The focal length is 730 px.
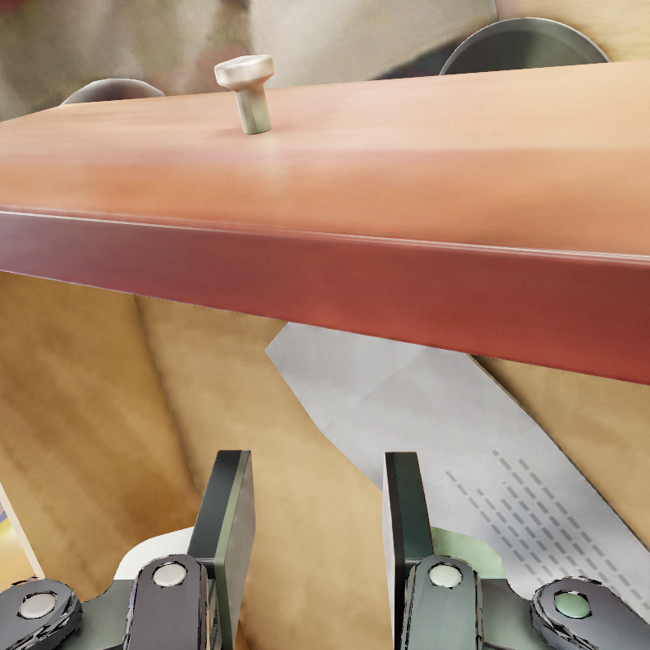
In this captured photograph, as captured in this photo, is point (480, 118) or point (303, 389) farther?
point (303, 389)

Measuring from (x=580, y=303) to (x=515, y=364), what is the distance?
15.0cm

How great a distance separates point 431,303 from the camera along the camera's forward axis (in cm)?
9.2

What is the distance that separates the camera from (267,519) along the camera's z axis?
362 millimetres

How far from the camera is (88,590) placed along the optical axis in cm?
34.7

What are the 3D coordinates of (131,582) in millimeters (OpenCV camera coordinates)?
(-33, 44, 123)

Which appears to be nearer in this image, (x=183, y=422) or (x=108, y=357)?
(x=108, y=357)

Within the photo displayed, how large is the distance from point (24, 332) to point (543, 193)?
26.0 centimetres

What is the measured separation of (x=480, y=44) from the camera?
3.822 feet

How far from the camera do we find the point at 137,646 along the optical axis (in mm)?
102

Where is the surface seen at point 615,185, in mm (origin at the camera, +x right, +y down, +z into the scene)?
(38, -18, 95)

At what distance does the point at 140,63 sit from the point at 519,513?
1709mm

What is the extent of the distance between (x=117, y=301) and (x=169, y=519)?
122mm

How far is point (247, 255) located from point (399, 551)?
5.7cm

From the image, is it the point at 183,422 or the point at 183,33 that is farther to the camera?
the point at 183,33

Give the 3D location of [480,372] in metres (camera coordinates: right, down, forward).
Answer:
(0.050, 0.015, 0.230)

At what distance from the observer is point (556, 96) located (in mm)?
154

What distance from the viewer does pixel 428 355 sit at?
9.36 inches

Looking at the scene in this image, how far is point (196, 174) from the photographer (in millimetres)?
147

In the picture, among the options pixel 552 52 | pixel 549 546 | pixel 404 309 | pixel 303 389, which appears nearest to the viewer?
pixel 404 309

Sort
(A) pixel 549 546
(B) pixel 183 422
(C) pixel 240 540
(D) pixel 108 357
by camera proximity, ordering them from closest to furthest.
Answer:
(C) pixel 240 540 < (A) pixel 549 546 < (D) pixel 108 357 < (B) pixel 183 422

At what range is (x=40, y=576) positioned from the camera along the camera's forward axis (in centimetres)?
33.2

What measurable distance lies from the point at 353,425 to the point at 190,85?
1.538 metres
